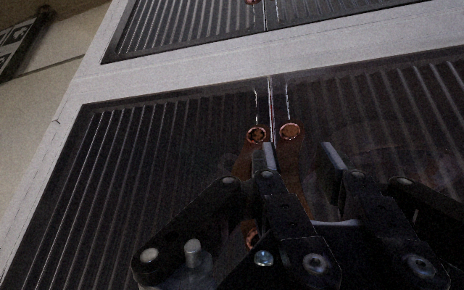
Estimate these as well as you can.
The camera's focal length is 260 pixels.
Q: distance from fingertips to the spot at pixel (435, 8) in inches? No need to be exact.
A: 8 inches.
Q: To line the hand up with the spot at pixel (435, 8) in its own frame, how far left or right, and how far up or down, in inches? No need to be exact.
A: 5 inches to the right, 4 inches up.
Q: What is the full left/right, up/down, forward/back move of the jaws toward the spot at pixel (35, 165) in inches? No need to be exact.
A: 9 inches to the left, 2 inches down, 2 inches forward.
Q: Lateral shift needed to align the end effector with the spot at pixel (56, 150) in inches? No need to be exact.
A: 8 inches to the left.
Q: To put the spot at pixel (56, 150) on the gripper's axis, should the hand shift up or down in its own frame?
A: Down.
